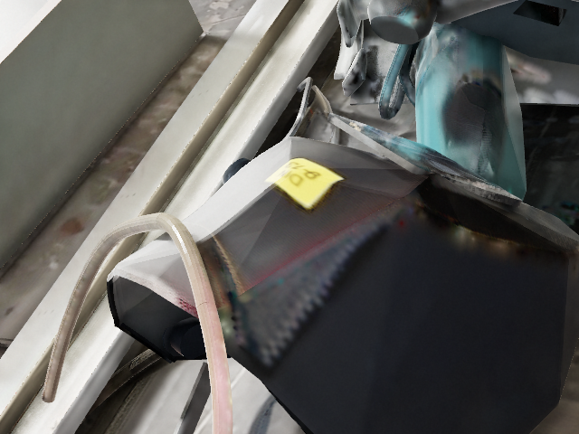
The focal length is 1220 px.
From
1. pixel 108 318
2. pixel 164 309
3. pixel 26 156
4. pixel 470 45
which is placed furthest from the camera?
pixel 26 156

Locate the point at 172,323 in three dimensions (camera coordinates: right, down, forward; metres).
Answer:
(-0.076, 0.069, 0.791)

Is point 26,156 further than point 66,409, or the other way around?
point 26,156

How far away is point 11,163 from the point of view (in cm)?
102.6

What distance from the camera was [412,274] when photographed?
2.060 ft

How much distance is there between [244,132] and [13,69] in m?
0.199

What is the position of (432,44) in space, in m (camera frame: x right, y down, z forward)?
(0.102, -0.122, 0.865)

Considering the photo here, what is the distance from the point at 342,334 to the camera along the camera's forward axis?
0.617 meters

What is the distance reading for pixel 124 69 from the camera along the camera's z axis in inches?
43.66

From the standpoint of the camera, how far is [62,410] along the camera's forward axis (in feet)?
2.828

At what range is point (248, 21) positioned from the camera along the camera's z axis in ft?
3.745

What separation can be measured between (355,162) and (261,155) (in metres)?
0.069

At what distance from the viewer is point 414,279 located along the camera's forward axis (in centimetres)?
62.9

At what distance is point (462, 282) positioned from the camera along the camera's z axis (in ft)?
2.129

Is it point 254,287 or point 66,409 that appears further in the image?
point 66,409

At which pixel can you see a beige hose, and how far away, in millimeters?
(184,237), 625 millimeters

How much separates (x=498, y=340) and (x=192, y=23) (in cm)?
59.2

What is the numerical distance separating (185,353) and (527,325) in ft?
0.751
